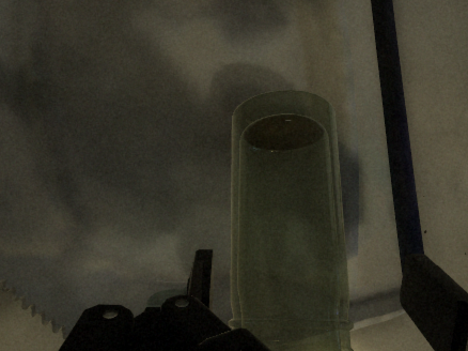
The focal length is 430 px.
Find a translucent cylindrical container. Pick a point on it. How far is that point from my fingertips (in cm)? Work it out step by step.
Where the fingertips would meet: at (303, 264), depth ≈ 17.0 cm
Translucent cylindrical container: at (297, 208), depth ≈ 15.0 cm
Forward = object depth - fingertip depth = 15.0 - 17.0 = -2.0 cm
Right of the fingertips ≈ -0.6 cm
Down from the fingertips ≈ -2.3 cm
Straight-line distance = sqrt(forward^2 + right^2 + down^2) = sqrt((-2.0)^2 + (-0.6)^2 + (-2.3)^2) = 3.1 cm
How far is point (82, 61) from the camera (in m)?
0.201
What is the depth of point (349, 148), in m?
0.200
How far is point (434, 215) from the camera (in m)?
0.214
